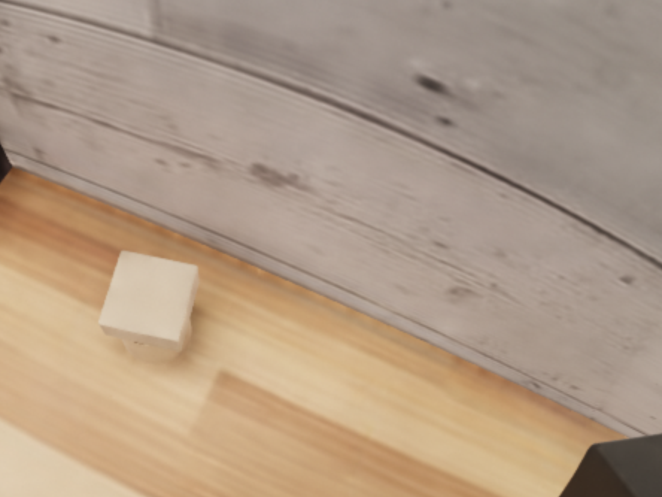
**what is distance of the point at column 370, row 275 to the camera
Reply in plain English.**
Along the camera's viewing axis, the point at column 370, row 275 is 22.5 cm out.

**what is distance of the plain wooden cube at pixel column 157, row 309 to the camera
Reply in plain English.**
Along the camera's viewing axis, the plain wooden cube at pixel column 157, row 309 is 19.9 cm out.

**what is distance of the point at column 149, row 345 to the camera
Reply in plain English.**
Along the camera's viewing axis, the point at column 149, row 345 is 20.7 cm out.

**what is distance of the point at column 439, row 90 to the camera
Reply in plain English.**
Along the camera's viewing axis, the point at column 439, row 90 is 13.5 cm out.

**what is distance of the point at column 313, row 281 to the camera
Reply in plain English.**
Along the camera's viewing axis, the point at column 313, row 281 is 24.9 cm out.

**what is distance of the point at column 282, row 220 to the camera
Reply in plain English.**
Along the camera's viewing axis, the point at column 282, row 220 is 21.4 cm out.

